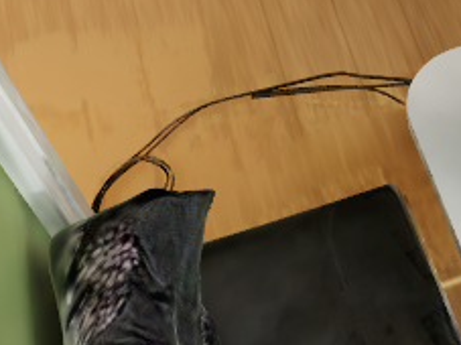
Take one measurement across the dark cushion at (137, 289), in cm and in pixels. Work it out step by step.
Actual span ~ 19.3 cm
Edges: (57, 298), (198, 283)
Apparent span = sqrt((198 - 57)**2 + (298 - 283)**2) = 142 px
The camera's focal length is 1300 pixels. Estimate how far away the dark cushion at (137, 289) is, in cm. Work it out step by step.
Depth = focal length * actual span / apparent span = 1300 * 19.3 / 142 = 176.7 cm
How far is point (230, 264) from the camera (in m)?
1.940
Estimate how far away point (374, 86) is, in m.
2.731
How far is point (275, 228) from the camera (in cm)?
197.1
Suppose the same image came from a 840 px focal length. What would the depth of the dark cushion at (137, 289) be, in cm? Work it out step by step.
Depth = focal length * actual span / apparent span = 840 * 19.3 / 142 = 114.2 cm
